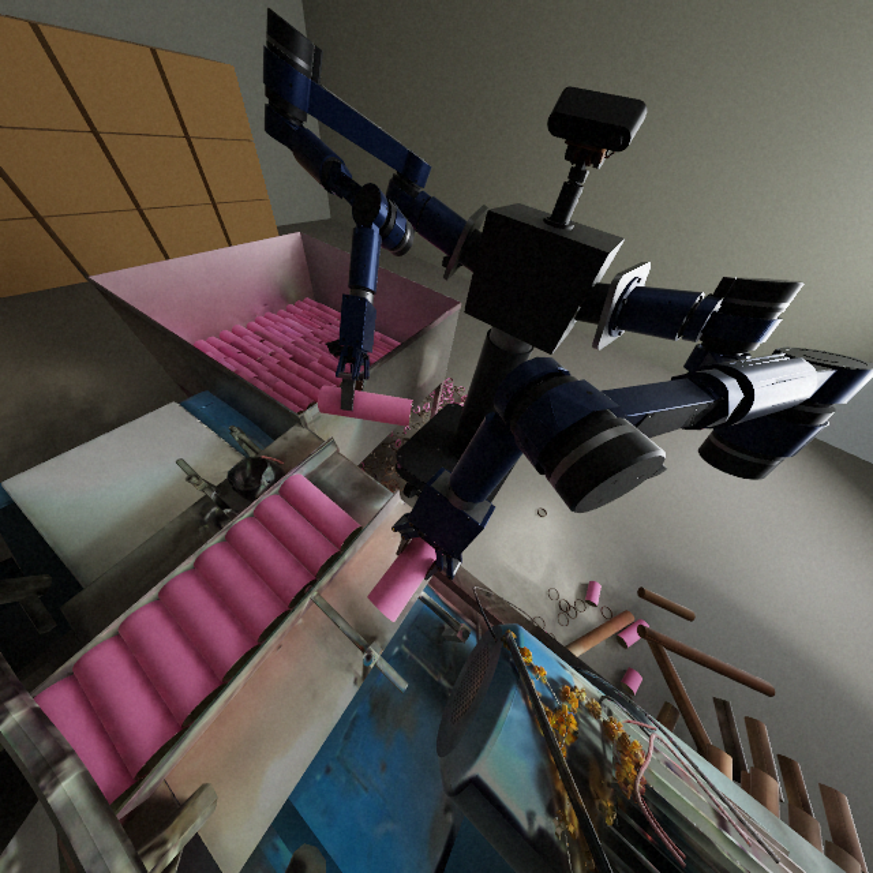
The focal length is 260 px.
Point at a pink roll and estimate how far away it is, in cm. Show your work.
Position in the image: (401, 587)
Edge pixels: (390, 567), (417, 587)
Apparent size = sqrt((417 - 390)^2 + (587 - 567)^2) = 34 px
Real size: about 5.0 cm
Distance = focal length * real size / apparent size = 260 * 5.0 / 34 = 38.2 cm
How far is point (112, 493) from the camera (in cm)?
61.8
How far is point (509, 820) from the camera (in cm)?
30.3
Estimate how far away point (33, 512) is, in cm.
57.0
